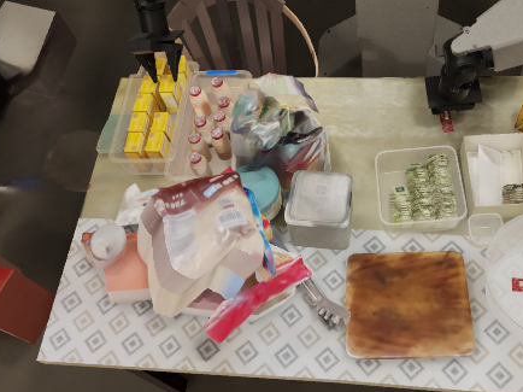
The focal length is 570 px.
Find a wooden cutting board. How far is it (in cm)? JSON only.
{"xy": [395, 312], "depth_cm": 99.9}
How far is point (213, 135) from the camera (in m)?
1.157
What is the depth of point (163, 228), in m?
0.938
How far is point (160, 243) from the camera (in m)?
0.929
